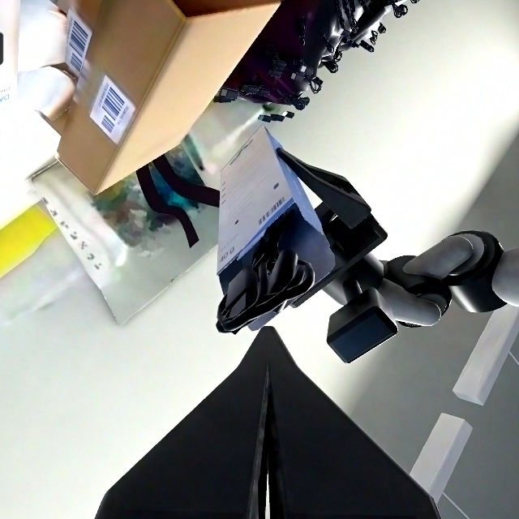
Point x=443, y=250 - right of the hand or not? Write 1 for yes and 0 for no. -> 1
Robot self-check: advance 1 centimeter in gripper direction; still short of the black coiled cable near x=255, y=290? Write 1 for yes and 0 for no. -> 1
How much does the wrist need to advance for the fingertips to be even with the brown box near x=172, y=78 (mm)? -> That'd be 278 millimeters.
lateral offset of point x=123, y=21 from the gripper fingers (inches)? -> Just about 4.9 inches to the left.
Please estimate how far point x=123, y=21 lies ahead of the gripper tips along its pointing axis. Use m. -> About 0.245 meters, forward only.
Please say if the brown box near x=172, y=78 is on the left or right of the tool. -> The brown box near x=172, y=78? left.
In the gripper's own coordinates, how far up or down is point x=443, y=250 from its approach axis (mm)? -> Go 50 millimeters down.
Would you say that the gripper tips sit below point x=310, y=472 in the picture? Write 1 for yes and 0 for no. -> 0.
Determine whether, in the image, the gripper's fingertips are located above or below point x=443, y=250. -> In the image, the gripper's fingertips are below point x=443, y=250.
